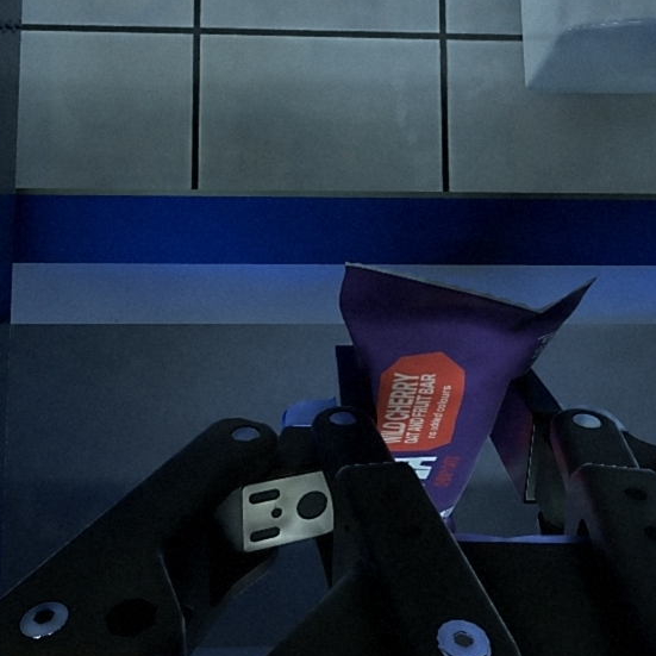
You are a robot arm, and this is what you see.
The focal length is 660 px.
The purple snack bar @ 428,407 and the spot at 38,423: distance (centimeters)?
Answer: 41.2 cm.
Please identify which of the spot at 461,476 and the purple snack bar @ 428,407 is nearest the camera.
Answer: The purple snack bar @ 428,407.
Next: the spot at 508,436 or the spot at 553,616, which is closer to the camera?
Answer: The spot at 553,616.
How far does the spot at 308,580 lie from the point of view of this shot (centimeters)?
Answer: 49.8 cm.
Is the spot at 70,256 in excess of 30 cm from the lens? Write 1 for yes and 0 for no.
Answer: 0
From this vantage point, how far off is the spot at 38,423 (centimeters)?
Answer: 48.7 cm.
